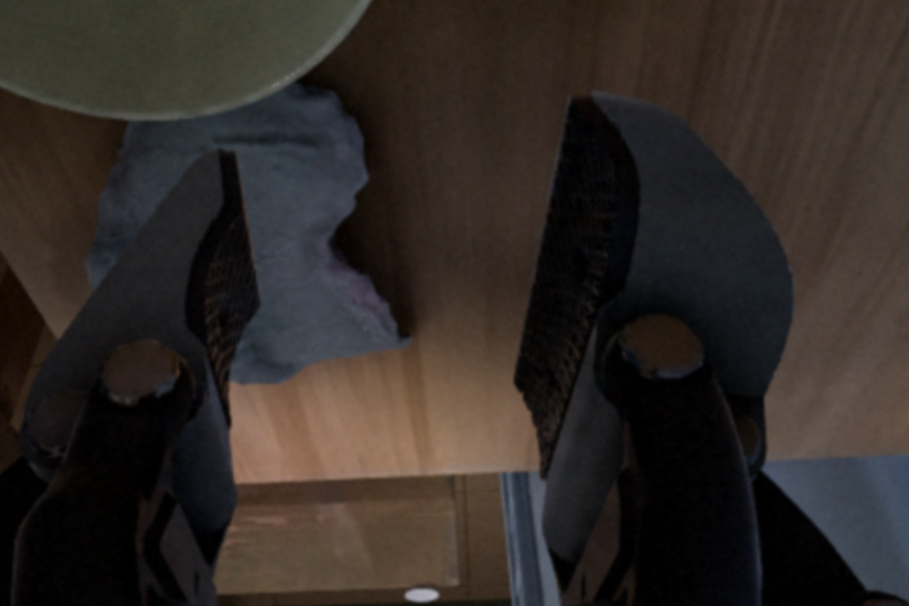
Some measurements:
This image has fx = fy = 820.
### my fingertips and the point at (x=441, y=172), less than 15 in apart? Answer yes or no.
Yes

### How far forward, along the gripper's axis, is the point at (x=307, y=27) from the tips of the jaws? Answer in inches. Tell me briefly.
2.2 in in the pointing direction.

### What lateral offset do the fingertips have to make up to be aligned with the point at (x=307, y=27)? Answer in inches. Answer in a sentence.
It comes to 0.8 in left.

